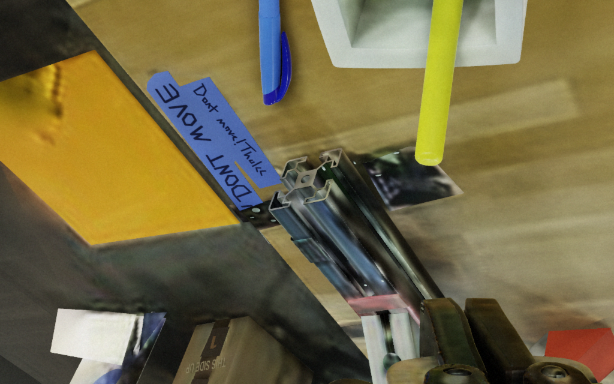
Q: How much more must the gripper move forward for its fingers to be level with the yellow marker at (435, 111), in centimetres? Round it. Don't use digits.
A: Six centimetres.
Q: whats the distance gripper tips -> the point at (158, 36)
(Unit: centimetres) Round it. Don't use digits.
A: Twenty-eight centimetres.
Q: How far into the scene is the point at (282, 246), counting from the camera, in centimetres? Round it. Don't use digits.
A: Fifty-two centimetres.
